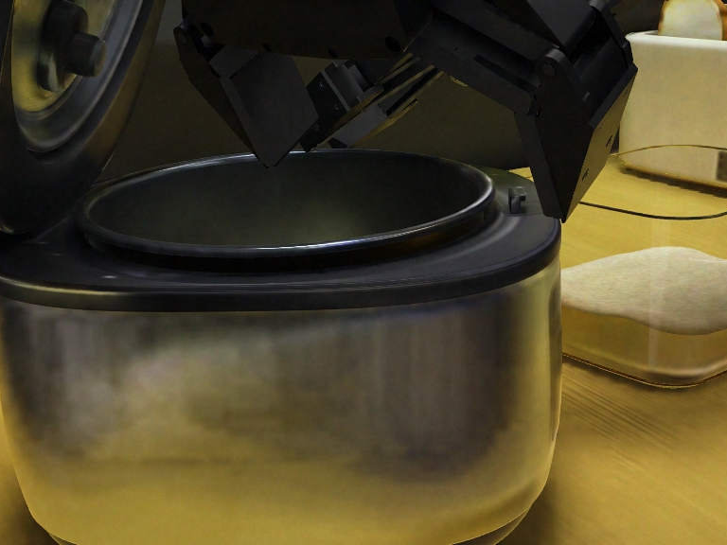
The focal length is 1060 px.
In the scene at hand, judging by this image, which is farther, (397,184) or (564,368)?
(564,368)

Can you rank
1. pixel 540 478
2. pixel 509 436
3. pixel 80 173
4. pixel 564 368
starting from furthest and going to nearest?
pixel 564 368 > pixel 80 173 > pixel 540 478 > pixel 509 436

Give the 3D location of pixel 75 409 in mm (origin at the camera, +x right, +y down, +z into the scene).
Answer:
(-119, 57, 443)

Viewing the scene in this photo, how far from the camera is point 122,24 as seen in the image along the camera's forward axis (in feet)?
1.928

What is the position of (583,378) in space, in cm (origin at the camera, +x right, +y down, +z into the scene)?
(14.6, 7.1, 70.3)

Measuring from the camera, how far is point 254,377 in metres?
0.426

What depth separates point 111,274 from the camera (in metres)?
0.445

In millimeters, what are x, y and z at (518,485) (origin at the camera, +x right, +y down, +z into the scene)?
(68, 94, 467)

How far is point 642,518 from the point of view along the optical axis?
1.759 ft

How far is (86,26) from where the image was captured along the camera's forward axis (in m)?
0.523

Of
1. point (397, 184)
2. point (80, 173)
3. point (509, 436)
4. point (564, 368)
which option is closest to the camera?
point (509, 436)

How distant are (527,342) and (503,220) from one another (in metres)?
0.075

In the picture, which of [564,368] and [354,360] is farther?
[564,368]

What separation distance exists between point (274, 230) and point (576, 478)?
0.222 metres

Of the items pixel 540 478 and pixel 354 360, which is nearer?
pixel 354 360

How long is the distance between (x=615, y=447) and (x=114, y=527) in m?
0.294

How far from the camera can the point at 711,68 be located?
3.679 feet

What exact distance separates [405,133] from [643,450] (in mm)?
701

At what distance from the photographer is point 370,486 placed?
0.439 m

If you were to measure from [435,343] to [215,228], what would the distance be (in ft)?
0.743

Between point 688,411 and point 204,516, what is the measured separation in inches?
13.19

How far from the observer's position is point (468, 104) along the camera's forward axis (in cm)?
125.2

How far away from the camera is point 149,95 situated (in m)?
1.095
